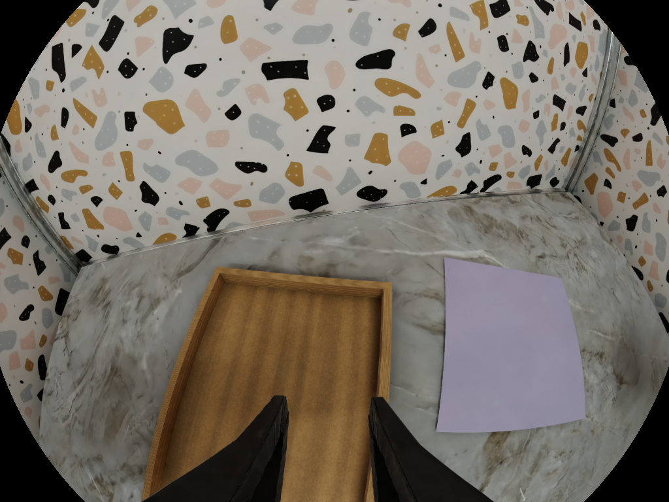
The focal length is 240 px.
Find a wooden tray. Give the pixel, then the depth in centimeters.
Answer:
(387, 299), 21.8 centimeters

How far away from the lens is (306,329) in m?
0.220

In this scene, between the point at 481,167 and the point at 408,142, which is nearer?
the point at 408,142

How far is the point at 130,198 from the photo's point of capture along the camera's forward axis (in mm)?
278

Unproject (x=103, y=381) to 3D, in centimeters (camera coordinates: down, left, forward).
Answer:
(15.9, 28.2, 17.0)

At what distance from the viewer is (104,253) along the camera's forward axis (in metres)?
0.330

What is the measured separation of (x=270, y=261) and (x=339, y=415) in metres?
0.189

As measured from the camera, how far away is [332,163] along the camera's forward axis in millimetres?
326

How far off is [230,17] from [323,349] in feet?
1.164

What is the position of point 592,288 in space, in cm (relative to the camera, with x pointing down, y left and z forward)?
(5.8, -39.6, 21.9)

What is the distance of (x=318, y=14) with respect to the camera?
176mm

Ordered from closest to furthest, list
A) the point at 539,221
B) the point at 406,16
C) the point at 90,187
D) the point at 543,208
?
the point at 406,16 → the point at 90,187 → the point at 539,221 → the point at 543,208

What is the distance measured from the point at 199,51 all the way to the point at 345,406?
0.382 metres

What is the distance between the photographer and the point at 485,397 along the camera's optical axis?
16.5 centimetres

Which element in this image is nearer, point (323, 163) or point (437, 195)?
point (323, 163)

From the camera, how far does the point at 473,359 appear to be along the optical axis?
0.192 metres

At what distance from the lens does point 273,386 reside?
7.20 inches

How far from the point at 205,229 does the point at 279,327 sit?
9.27 inches
